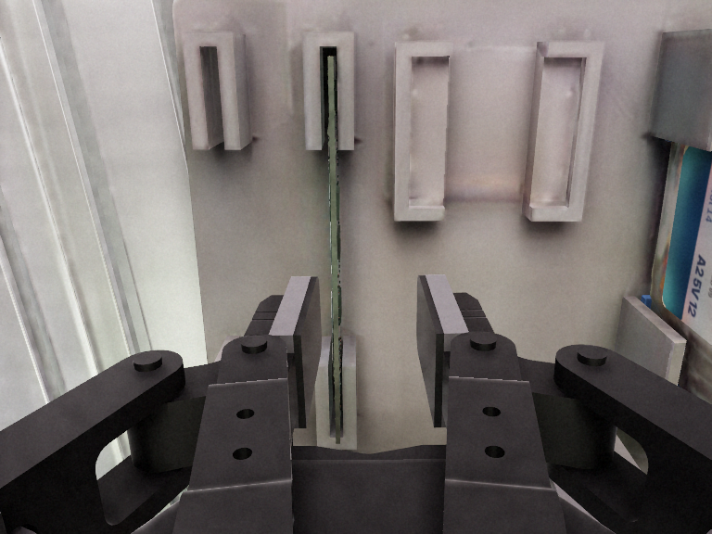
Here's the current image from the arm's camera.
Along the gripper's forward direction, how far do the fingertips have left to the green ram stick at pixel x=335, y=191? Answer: 4.6 cm along the approach axis.
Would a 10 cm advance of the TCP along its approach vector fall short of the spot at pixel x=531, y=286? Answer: No.
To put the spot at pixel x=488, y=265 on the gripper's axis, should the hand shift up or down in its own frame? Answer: For pointing at the spot at pixel x=488, y=265, the required vertical shift in the gripper's own frame is down.
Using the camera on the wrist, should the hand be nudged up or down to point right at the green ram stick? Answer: It has to go up to point at the green ram stick.
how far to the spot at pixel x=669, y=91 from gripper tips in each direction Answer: 9.8 cm to the right, 5.2 cm up and 6.6 cm forward, gripper frame.
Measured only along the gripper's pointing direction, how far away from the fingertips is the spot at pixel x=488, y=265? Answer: I'd say 7.6 cm.
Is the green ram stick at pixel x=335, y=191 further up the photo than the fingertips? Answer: Yes.
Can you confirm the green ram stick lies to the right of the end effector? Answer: No.
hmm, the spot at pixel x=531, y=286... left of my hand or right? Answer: For the spot at pixel x=531, y=286, it's right.
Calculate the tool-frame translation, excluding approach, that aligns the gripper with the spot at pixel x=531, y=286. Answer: The sideways and vertical offset from the gripper's axis to the spot at pixel x=531, y=286 is 6.3 cm to the right and 2.1 cm down.
